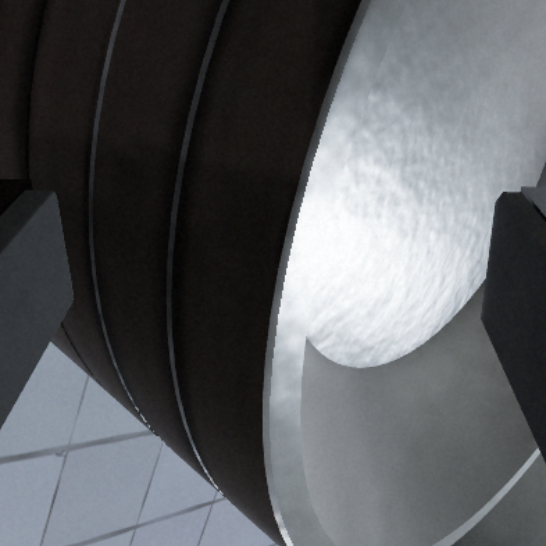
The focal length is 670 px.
3D dist pixel (227, 122) to pixel (22, 284) ... 1.7 in
pixel (38, 234) z distance from camera ... 2.7 in
pixel (254, 304) z distance from camera ... 3.9 in
